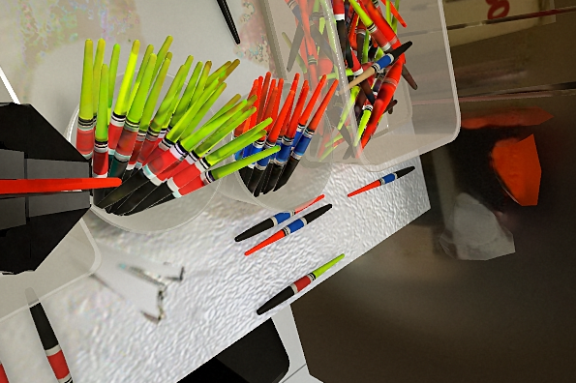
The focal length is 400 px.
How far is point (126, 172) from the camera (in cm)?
27.6
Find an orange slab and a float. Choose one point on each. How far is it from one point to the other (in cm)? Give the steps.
Orange slab: pixel (523, 185), depth ≈ 62.7 cm
Float: pixel (36, 311), depth ≈ 27.1 cm
Gap in the image plane ≈ 56.4 cm
Depth gap = 62.7 - 27.1 = 35.6 cm
Total distance = √(gap in the image plane² + depth gap²) = √(56.4² + 35.6²) = 66.7 cm
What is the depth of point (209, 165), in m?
0.277
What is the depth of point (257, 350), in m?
0.987
